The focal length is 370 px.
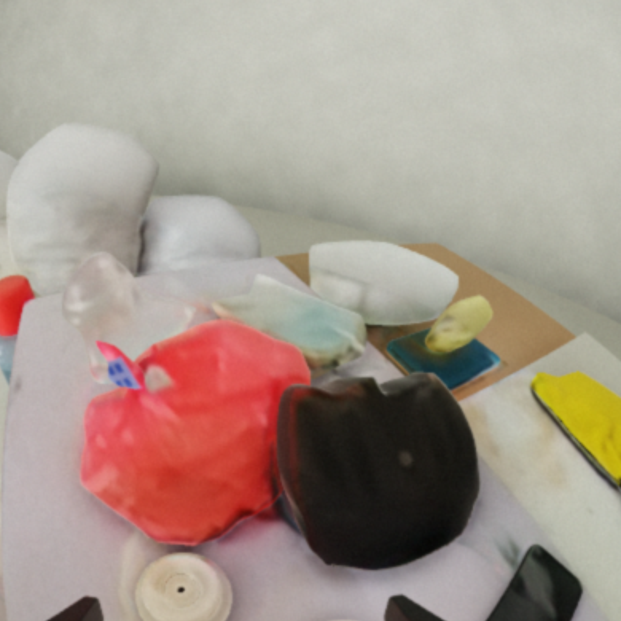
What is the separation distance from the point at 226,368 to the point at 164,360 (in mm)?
57

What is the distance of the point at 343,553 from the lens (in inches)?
8.80

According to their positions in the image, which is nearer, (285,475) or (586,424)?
(285,475)

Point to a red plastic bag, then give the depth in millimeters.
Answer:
(183,464), 257 millimeters

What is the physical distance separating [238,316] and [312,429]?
0.24m

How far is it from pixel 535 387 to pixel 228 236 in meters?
0.83

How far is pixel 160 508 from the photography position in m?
0.23

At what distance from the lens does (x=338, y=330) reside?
1.605ft

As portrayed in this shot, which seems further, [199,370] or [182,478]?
[199,370]

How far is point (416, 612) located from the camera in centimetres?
7.5

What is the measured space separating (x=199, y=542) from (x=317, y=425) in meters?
0.13

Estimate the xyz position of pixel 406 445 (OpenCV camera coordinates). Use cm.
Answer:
(8.6, 11.2, 29.9)

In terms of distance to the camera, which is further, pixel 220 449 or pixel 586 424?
pixel 586 424

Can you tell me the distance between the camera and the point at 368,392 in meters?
0.34

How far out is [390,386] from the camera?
0.38 meters

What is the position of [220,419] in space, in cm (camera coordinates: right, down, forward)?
(-7.2, 8.9, 28.7)

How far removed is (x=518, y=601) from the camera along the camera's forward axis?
0.717ft

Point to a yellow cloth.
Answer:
[602, 416]

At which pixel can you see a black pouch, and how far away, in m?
(392, 457), 0.285 m

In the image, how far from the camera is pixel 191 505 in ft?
0.80
